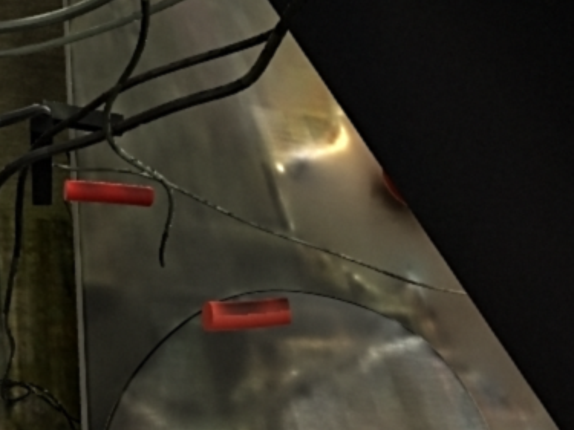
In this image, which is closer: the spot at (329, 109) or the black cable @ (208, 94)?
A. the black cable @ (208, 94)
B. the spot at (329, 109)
A. the black cable @ (208, 94)
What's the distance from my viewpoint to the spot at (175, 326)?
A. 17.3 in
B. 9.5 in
A. 17.3 in
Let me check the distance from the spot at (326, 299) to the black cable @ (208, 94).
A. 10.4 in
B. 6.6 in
B. 6.6 in
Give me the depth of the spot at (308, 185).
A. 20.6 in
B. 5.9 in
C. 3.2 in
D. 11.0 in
A. 20.6 in
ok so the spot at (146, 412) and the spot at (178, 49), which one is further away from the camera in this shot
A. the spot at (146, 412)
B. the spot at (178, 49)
B. the spot at (178, 49)
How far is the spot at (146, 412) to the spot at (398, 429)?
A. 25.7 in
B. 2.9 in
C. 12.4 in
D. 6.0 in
D. 6.0 in
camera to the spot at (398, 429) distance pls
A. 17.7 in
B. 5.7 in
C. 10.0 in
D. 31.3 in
A. 17.7 in
